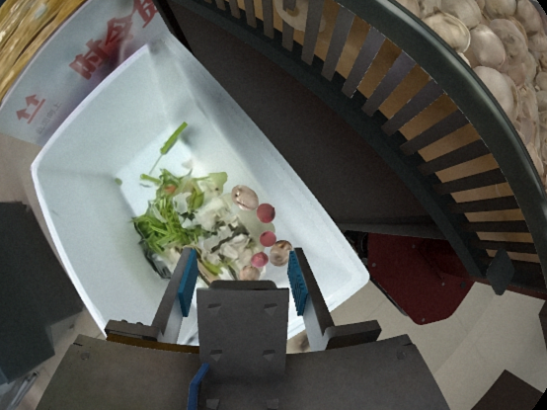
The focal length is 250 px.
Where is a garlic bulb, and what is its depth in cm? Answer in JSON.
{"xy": [278, 249], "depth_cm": 56.4}
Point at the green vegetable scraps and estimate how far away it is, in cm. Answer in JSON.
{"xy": [167, 227], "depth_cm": 63.3}
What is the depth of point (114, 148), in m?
0.599
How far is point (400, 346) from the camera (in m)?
0.073
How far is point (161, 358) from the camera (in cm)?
7.5
